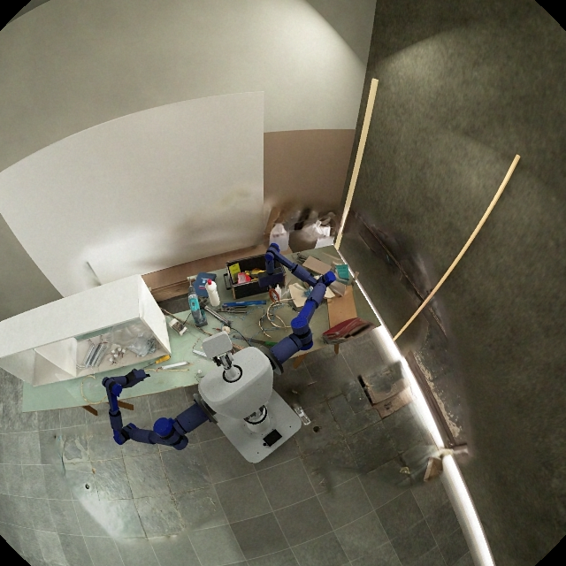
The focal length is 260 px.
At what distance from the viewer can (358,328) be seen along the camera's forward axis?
1674mm

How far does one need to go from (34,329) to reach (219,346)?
4.122ft

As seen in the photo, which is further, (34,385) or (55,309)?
(34,385)

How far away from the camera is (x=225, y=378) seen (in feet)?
3.406

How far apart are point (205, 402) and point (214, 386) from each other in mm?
94

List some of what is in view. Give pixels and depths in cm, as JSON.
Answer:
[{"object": "flat brown board", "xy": [341, 309], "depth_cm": 179.5}, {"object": "dark red tapered bag", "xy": [339, 336], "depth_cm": 163.2}, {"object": "black toolbox", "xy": [260, 260], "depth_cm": 191.2}]

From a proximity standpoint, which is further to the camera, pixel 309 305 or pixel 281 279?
pixel 281 279

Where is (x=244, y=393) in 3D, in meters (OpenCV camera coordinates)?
(-0.160, 0.457, 1.011)

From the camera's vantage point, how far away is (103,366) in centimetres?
141.0

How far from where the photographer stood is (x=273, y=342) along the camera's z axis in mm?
1611

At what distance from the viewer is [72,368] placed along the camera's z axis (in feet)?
4.352

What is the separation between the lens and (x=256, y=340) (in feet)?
5.347

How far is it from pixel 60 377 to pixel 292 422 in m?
1.808

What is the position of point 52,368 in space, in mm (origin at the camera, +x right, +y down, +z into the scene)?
(-1711, 634, 1330)

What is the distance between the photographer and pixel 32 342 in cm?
98.9

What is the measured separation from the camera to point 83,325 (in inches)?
43.33

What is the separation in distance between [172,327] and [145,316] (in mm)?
404

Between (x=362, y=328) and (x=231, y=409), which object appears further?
(x=362, y=328)
